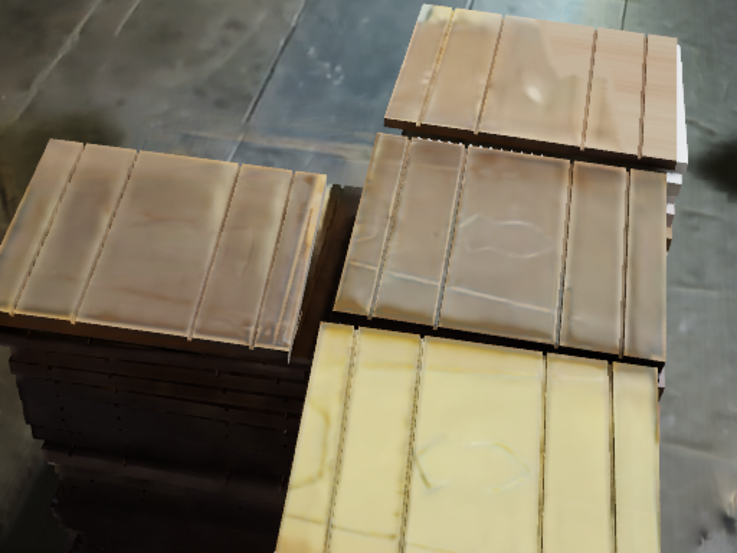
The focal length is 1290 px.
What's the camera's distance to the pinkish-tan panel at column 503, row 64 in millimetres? 659 mm
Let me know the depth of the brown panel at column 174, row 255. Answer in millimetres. 578 mm
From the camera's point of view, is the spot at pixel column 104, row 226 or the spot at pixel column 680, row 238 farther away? The spot at pixel column 680, row 238
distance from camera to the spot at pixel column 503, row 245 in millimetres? 565 mm
